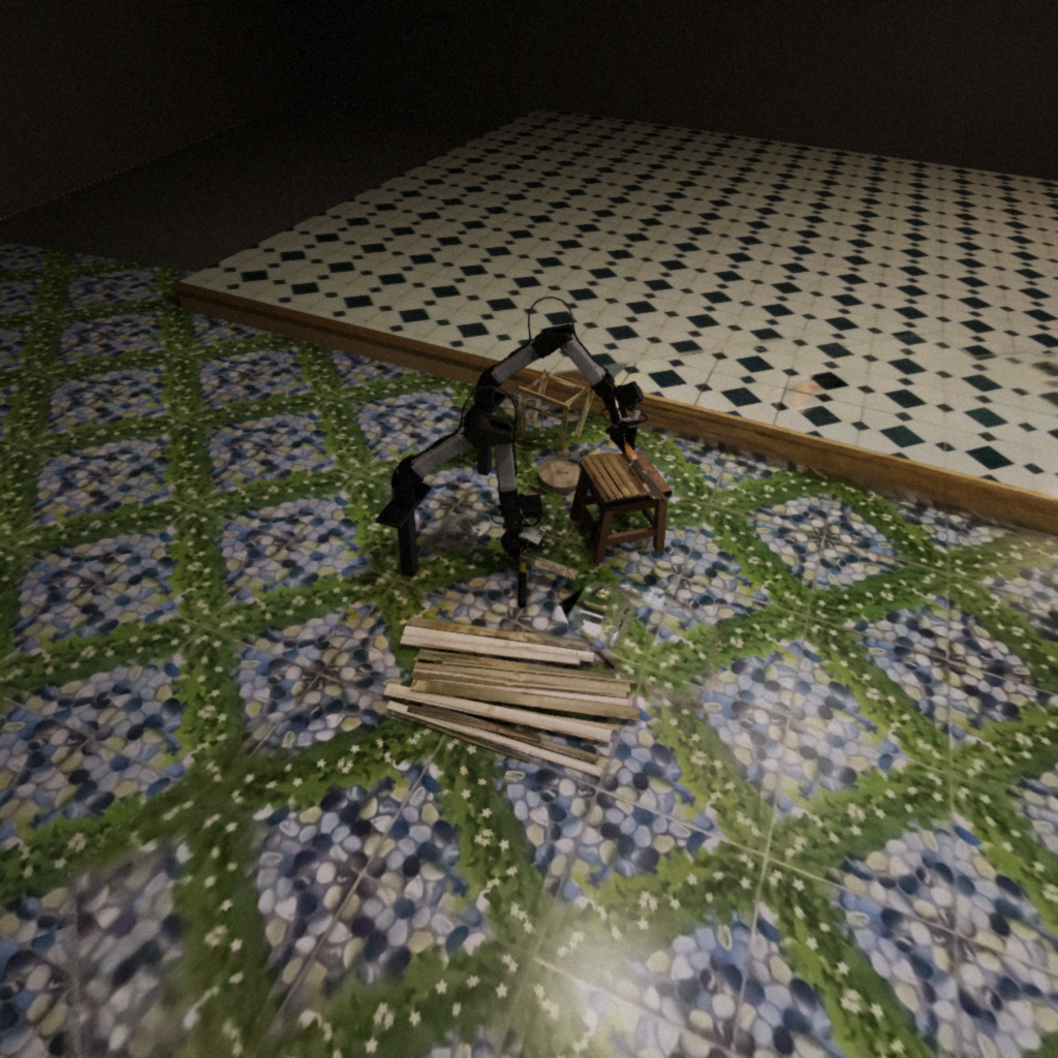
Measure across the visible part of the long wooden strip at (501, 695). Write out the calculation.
Real span ≈ 64.5 cm
Endpoints: (411, 683), (639, 714)
Span in pixels = √((639 - 411)² + (714 - 683)²) = 230 px
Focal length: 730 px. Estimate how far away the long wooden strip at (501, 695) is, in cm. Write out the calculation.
Depth = focal length · real span / span in pixels = 730 · 64.5 / 230 = 204.7 cm
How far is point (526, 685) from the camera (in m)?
2.094
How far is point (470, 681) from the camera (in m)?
2.097
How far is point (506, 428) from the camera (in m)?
2.144
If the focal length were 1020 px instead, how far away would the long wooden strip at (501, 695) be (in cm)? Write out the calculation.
Depth = focal length · real span / span in pixels = 1020 · 64.5 / 230 = 286.0 cm
